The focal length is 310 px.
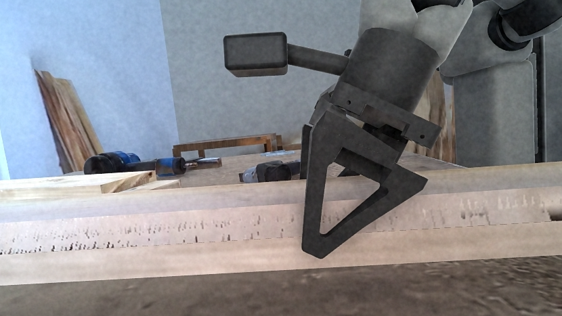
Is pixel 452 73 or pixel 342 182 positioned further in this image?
pixel 452 73

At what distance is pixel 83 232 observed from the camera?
0.199 metres

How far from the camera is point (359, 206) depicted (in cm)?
18.9

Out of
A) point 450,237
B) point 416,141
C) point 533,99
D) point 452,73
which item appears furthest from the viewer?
point 452,73

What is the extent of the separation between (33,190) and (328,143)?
62.1cm

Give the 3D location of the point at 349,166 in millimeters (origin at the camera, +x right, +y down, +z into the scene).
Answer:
(39, 5, 177)

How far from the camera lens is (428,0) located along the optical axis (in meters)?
0.217

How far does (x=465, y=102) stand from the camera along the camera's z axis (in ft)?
2.532

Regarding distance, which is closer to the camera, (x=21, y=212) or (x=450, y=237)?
(x=450, y=237)

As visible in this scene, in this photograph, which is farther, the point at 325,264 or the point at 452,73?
the point at 452,73

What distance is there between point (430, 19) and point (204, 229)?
0.196 metres

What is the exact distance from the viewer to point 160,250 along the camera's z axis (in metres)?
0.199

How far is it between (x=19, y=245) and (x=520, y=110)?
2.764 feet

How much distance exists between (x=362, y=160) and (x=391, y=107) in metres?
0.033

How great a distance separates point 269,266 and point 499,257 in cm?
14.2

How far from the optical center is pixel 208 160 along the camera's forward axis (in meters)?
1.087

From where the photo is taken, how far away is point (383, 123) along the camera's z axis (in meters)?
0.222

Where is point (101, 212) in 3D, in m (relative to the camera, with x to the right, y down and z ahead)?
(-0.122, 0.037, 0.208)

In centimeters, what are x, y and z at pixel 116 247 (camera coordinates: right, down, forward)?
(-10.7, 5.8, 19.9)

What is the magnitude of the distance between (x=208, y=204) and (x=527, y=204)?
0.649 feet

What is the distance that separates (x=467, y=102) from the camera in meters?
0.763

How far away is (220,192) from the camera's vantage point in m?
0.242

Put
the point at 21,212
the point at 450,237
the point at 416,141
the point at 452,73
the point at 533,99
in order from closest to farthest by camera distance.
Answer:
1. the point at 416,141
2. the point at 450,237
3. the point at 21,212
4. the point at 533,99
5. the point at 452,73
